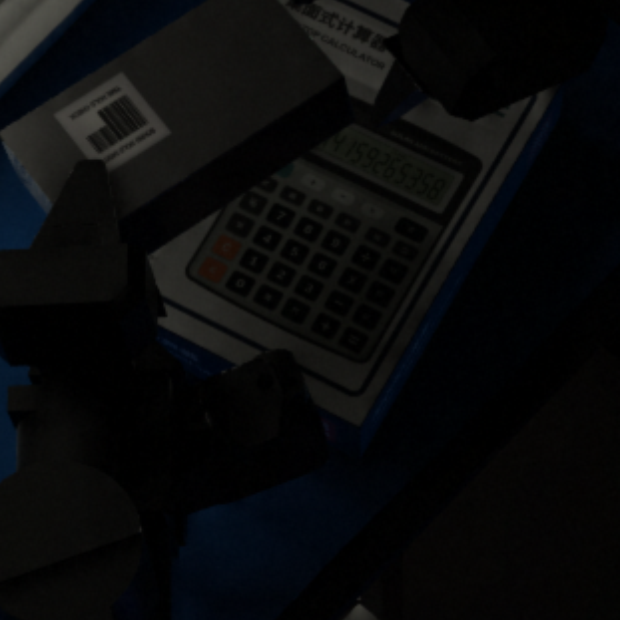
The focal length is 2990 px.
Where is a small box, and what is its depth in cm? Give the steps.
Pixel: (188, 106)
Endpoints: (131, 49), (230, 203)
Apparent size = √((230 − 131)² + (203 − 49)²) = 183 px
Real size ≈ 7.1 cm
Distance = focal length × real size ÷ apparent size = 2990 × 7.1 ÷ 183 = 116.0 cm
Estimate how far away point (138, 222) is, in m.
1.130
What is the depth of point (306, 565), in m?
1.212
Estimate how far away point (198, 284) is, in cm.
122.6
